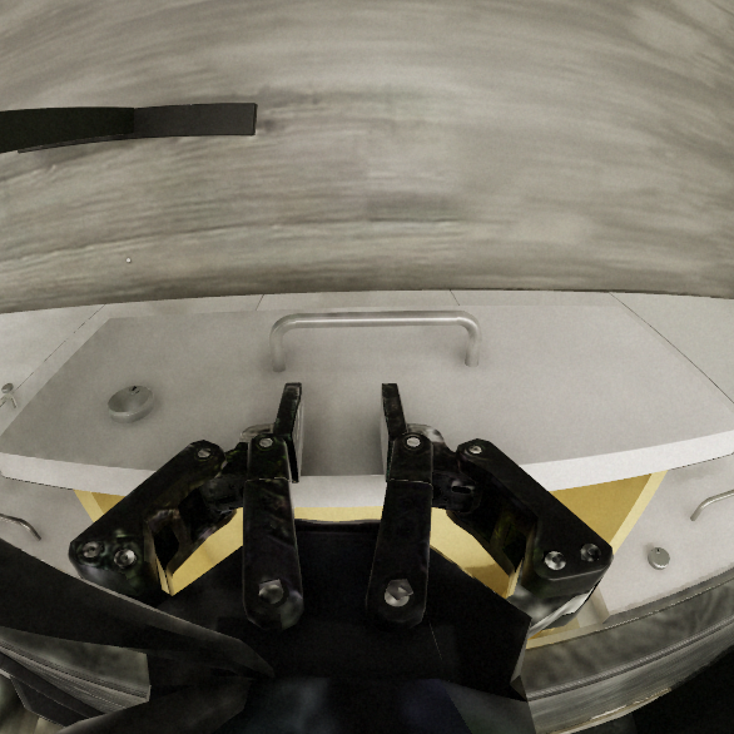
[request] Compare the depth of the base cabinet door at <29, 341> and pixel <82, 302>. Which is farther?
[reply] Pixel <82, 302>.
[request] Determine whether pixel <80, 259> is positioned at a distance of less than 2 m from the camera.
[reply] Yes.
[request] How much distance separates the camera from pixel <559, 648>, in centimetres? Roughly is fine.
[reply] Approx. 25 cm.
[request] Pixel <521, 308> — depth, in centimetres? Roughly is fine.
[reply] Approx. 28 cm.
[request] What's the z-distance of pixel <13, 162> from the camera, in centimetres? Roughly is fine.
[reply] Approx. 72 cm.
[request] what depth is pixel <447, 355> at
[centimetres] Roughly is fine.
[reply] Approx. 23 cm.
